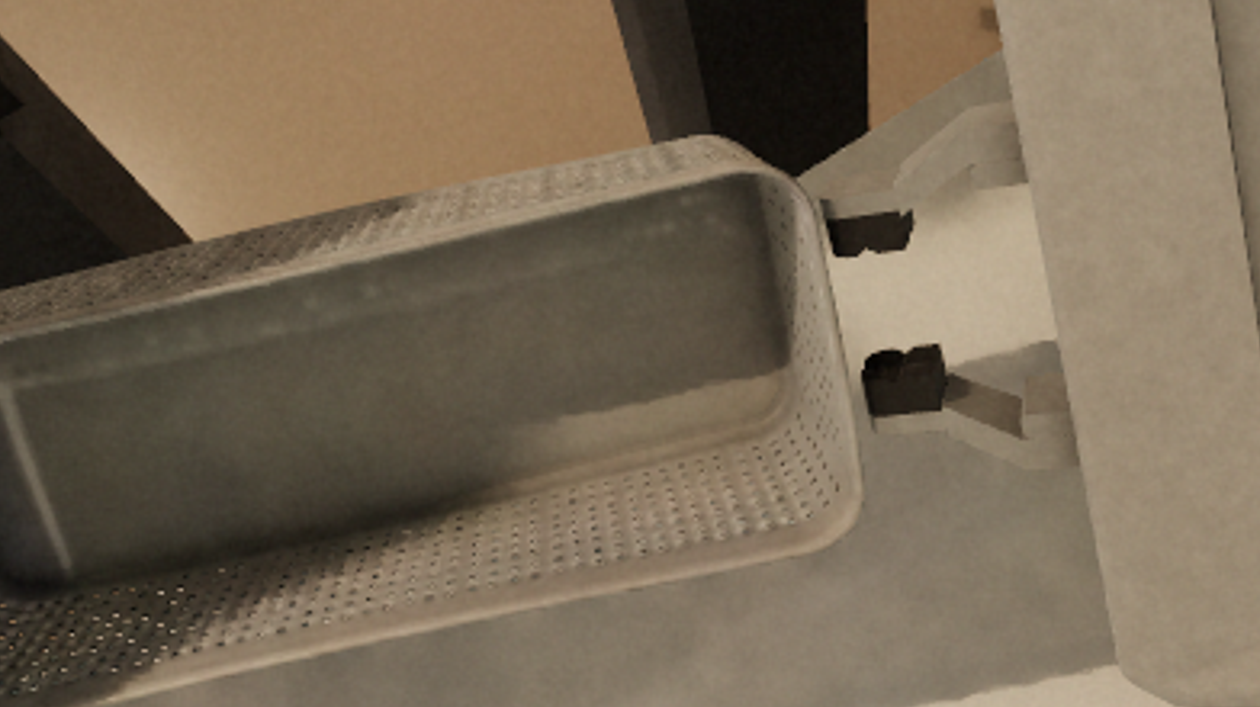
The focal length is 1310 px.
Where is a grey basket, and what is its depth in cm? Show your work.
Position in the image: (589, 284)
Endpoints: (274, 222), (367, 645)
Size in pixels = sqrt((367 - 274)^2 + (645 - 222)^2) = 433 px
Physical size ≈ 10.6 cm
Distance from the camera = focal length * physical size / size in pixels = 1310 * 10.6 / 433 = 32.1 cm
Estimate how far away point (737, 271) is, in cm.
35.3
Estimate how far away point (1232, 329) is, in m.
0.266
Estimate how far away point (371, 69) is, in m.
1.594
